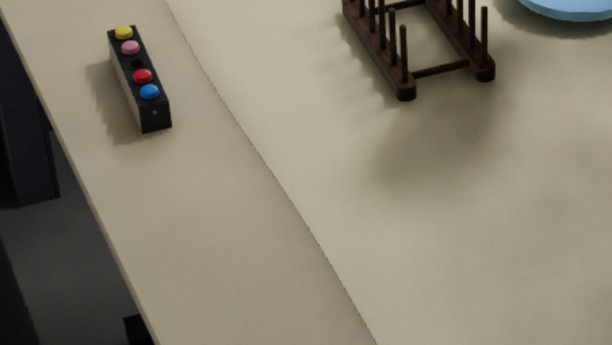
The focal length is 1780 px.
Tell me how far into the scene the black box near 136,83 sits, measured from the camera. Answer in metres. Approximately 2.09 meters
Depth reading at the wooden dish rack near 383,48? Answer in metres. Approximately 2.15 meters
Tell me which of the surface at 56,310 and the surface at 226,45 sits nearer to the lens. The surface at 226,45
